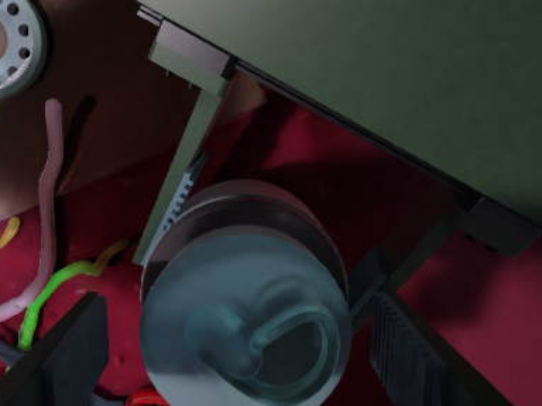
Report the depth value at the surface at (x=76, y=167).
The surface at (x=76, y=167) sits about 227 mm away.
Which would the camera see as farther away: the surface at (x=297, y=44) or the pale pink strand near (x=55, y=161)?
The pale pink strand near (x=55, y=161) lies farther out.
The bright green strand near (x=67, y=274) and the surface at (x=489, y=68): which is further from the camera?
Probably the bright green strand near (x=67, y=274).
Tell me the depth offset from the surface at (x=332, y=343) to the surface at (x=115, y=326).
My estimate is 110 mm.
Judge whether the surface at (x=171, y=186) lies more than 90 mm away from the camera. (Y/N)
Y
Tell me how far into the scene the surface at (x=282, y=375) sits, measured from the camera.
150 mm or so.
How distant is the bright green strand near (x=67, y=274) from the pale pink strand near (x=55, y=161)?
~57 mm
